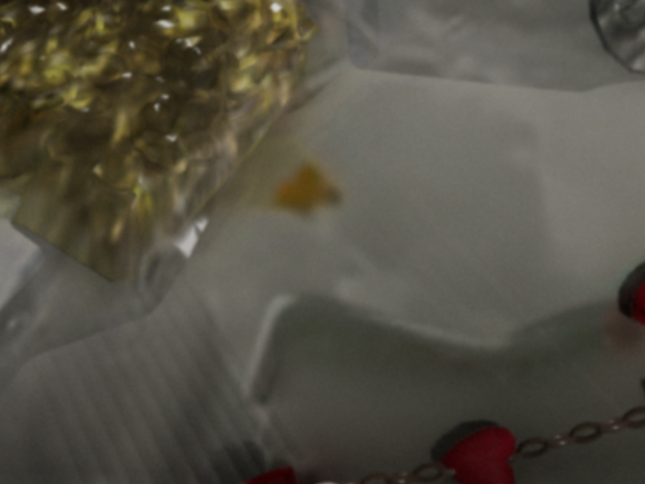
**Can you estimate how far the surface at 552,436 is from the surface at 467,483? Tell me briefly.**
About 1 cm.

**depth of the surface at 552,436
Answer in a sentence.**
I'd say 18 cm.

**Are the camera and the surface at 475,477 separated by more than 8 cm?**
Yes.

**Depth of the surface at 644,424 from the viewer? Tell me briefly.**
Around 18 cm.

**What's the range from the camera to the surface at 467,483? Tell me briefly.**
18 cm, roughly.

